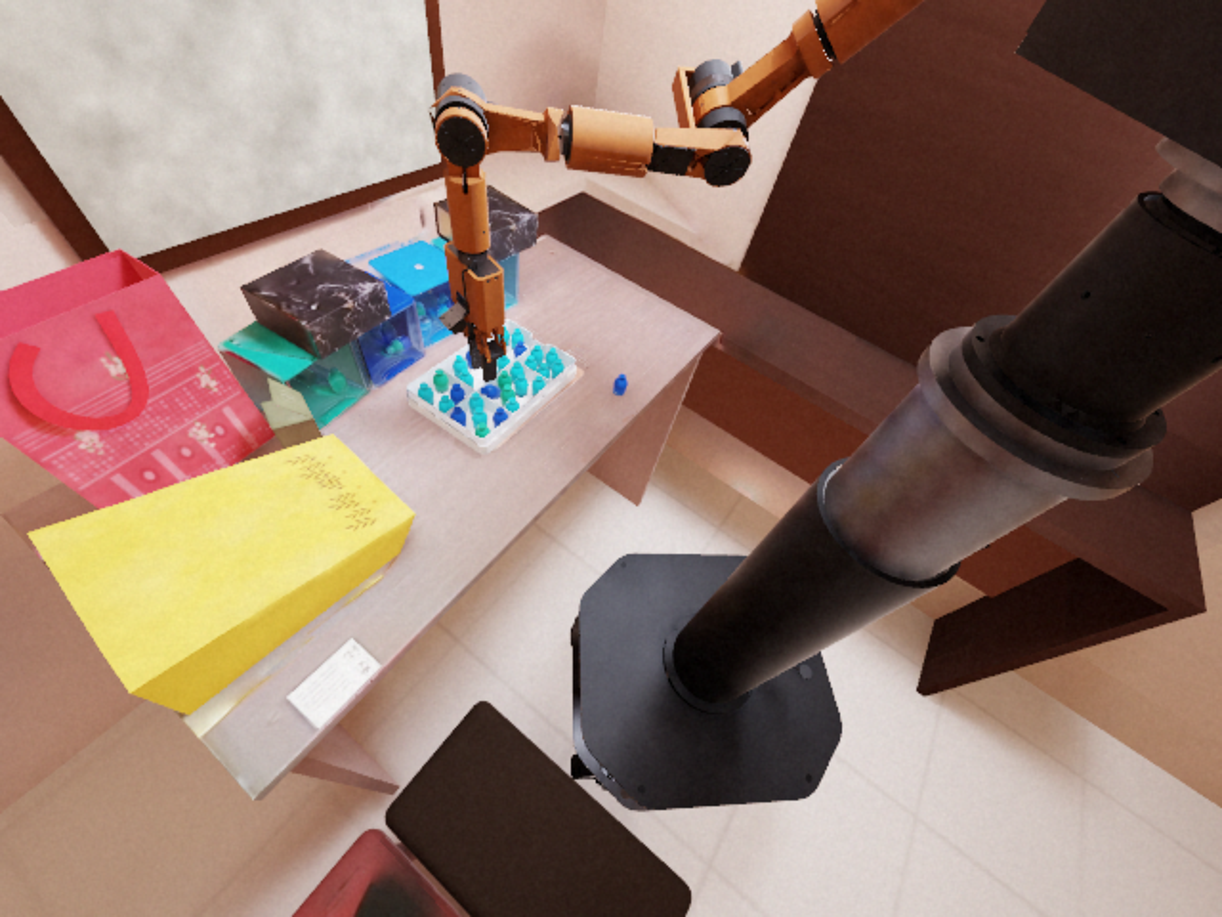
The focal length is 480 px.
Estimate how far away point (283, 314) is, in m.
0.644
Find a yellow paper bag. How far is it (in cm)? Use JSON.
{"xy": [209, 579], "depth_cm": 50.8}
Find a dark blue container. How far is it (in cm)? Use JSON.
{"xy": [379, 363], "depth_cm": 79.4}
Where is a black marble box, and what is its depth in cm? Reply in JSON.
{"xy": [317, 300], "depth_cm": 66.4}
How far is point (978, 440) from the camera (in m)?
0.333
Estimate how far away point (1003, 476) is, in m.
0.347
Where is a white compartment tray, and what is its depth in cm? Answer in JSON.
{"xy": [516, 417], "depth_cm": 80.4}
